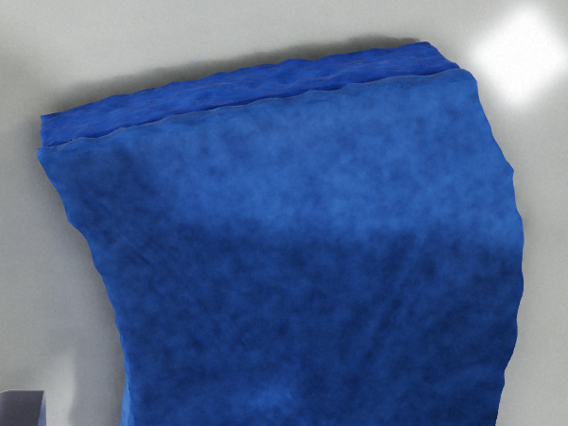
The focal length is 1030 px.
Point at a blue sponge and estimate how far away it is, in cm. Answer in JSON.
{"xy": [231, 237], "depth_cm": 16.1}
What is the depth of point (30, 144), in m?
0.181
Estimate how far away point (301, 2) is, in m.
0.175
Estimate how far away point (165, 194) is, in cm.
15.8
